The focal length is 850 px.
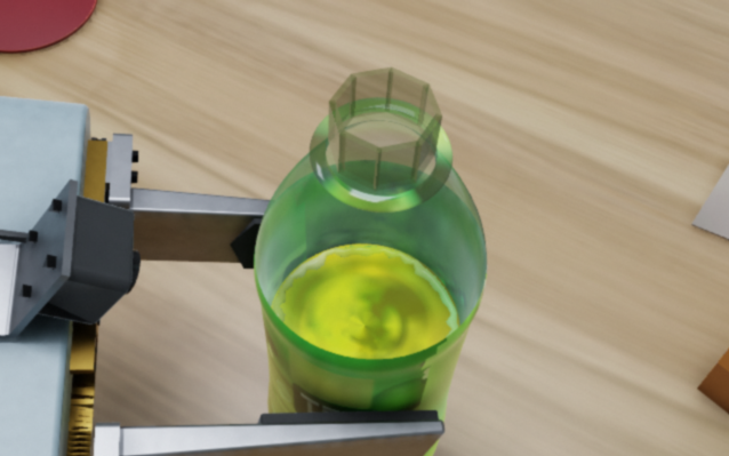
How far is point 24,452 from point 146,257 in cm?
8.9

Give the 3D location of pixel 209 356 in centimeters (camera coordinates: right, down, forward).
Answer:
(-7.3, 6.1, 40.3)

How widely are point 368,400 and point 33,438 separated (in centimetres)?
8.6

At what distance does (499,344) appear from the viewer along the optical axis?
1.348 feet

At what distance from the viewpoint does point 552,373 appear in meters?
0.404

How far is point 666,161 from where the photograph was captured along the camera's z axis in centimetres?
47.4

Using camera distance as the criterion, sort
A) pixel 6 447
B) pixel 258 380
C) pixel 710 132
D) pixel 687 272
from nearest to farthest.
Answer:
1. pixel 6 447
2. pixel 258 380
3. pixel 687 272
4. pixel 710 132

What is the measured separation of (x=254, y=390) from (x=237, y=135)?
15.2 cm

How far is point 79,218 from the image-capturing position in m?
0.206

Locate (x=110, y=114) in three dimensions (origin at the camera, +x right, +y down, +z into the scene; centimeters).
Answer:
(-14.4, -6.4, 48.1)

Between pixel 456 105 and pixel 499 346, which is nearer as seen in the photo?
pixel 499 346

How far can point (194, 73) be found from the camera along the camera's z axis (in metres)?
0.499

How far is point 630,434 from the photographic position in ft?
1.274

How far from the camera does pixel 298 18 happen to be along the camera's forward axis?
52.6 cm

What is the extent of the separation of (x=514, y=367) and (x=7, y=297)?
9.89 inches

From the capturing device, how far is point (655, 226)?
1.478 ft

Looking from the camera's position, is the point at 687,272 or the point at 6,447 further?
the point at 687,272

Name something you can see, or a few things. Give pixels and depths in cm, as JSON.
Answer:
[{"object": "green plastic drink bottle", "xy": [358, 207], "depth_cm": 18.3}]
